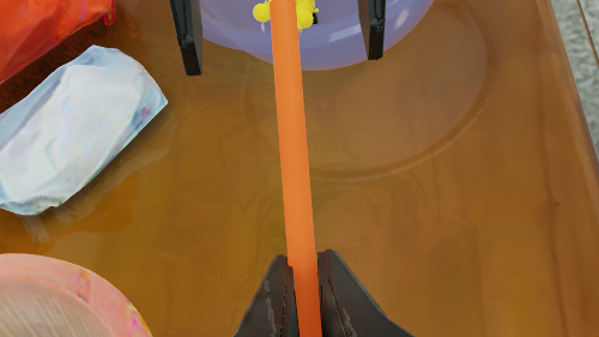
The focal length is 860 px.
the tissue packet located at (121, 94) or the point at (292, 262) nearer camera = point at (292, 262)
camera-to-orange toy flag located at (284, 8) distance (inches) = 5
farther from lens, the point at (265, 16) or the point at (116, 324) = point at (265, 16)
